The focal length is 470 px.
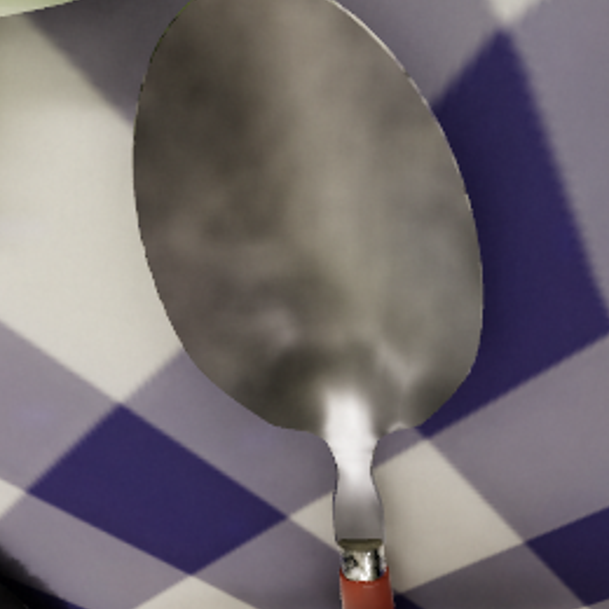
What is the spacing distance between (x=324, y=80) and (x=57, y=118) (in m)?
0.043

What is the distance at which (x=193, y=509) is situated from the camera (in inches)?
4.26

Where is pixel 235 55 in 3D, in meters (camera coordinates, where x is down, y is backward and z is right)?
(-0.016, -0.049, -0.003)

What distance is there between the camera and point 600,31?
2.45 inches

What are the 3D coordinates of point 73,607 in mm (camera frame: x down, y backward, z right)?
(94, -136, -68)

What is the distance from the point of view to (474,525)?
9.7cm

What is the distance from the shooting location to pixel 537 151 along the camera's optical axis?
0.221ft

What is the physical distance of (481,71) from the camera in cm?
6.6

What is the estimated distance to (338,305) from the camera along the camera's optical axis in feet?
0.247

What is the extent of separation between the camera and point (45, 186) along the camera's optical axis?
0.083 meters

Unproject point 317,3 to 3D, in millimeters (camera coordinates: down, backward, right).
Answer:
(-19, -44, 3)

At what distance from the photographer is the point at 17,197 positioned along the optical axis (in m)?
0.084

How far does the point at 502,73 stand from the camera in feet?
0.216
